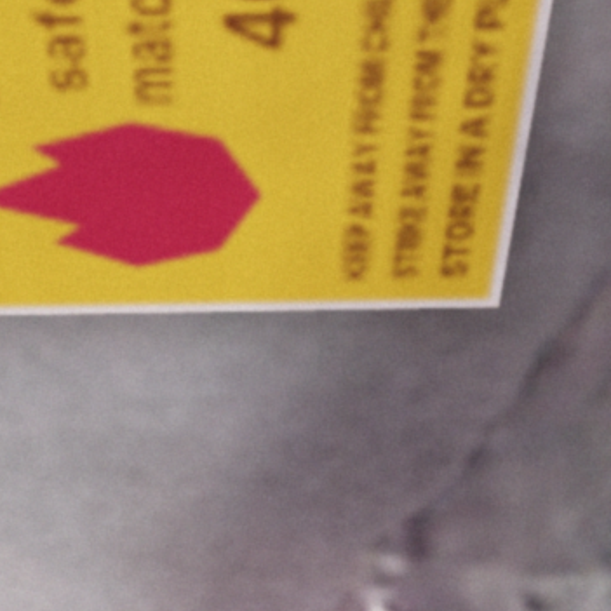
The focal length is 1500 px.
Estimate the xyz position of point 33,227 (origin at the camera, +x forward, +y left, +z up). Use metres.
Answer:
(0.106, 0.019, 0.006)

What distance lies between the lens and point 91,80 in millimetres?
98

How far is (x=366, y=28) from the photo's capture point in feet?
0.318

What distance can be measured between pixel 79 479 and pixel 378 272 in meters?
0.051

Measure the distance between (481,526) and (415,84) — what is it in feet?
0.231

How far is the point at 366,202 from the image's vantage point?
10.7 centimetres

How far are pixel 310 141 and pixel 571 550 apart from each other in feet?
0.248

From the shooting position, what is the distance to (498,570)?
0.164m

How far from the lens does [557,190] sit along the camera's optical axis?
129mm

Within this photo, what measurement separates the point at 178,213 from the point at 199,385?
38mm

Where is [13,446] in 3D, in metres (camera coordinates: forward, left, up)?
(0.145, 0.029, -0.014)

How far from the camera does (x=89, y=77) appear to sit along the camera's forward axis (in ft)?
0.321

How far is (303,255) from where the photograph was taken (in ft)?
0.359

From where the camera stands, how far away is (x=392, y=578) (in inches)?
6.45

